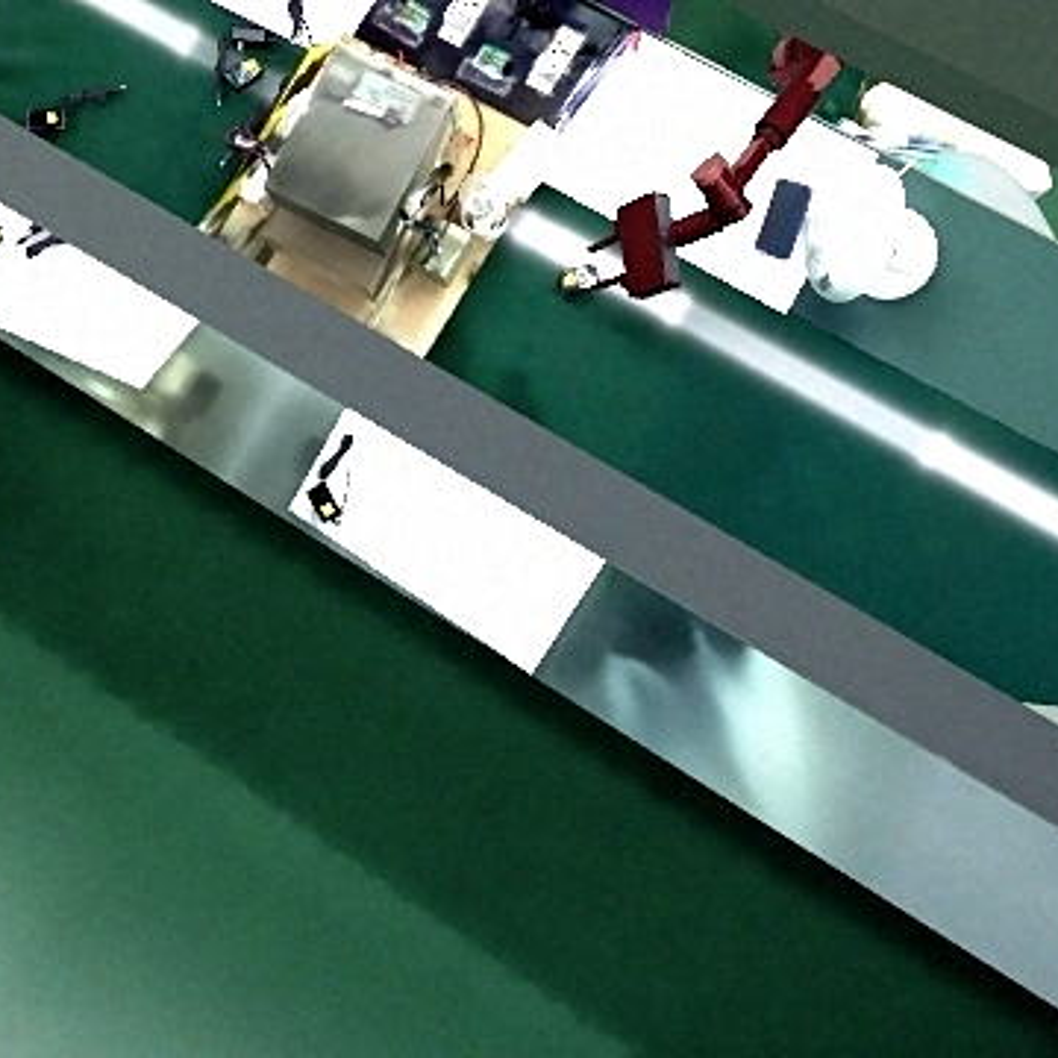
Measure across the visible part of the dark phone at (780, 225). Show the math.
Physical size ≈ 14.1 cm
Endpoints: (771, 255), (795, 182)
Size in the image = √((795 - 771)² + (255 - 182)²) = 77 px
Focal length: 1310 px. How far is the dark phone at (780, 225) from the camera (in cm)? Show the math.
Depth = focal length × physical size / size in the image = 1310 × 14.1 / 77 = 239.9 cm
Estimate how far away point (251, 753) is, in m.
3.209
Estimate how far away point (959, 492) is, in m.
2.284
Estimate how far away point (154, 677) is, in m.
3.261
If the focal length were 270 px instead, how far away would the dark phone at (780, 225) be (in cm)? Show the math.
Depth = focal length × physical size / size in the image = 270 × 14.1 / 77 = 49.4 cm
